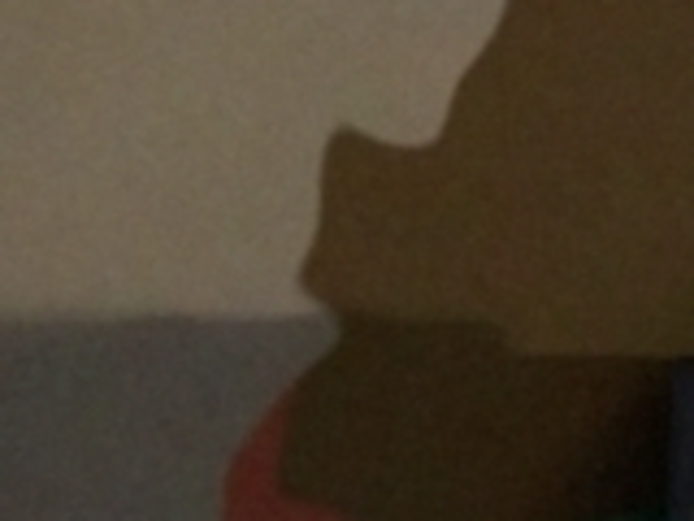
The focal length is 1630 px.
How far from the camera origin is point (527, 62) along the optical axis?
0.107 m

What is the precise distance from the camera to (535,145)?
10.8 cm

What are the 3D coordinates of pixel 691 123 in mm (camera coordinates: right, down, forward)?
(22, -9, 109)

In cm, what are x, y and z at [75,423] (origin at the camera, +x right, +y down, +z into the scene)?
(-1.8, 1.1, 11.0)

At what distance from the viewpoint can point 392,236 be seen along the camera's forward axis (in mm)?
109

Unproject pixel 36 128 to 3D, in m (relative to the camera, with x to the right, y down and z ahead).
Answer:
(-0.020, -0.009, 0.105)

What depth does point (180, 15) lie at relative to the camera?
0.104 m

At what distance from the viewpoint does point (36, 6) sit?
0.339 feet

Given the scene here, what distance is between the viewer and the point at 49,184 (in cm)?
10.6

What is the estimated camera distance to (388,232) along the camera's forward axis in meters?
0.109

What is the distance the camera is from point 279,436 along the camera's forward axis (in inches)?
4.40

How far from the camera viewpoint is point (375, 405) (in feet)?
0.367
